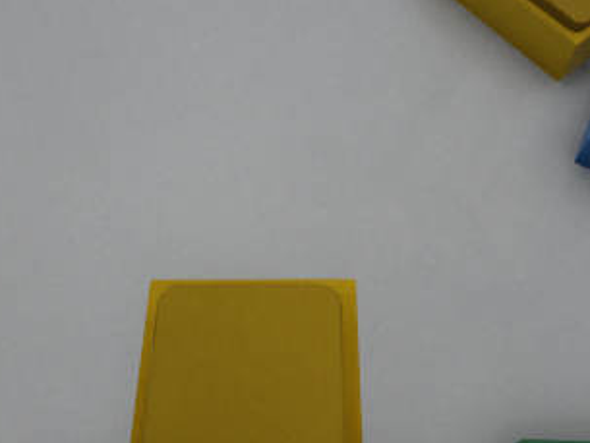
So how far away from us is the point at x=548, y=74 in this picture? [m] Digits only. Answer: 0.224
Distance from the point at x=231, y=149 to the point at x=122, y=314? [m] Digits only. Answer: 0.058
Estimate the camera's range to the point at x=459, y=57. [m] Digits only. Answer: 0.227
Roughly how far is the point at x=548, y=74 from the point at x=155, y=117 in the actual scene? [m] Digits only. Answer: 0.129
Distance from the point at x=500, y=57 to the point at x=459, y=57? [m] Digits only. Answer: 0.014
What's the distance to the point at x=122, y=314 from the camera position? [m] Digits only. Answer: 0.189
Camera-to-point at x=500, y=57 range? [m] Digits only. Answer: 0.227
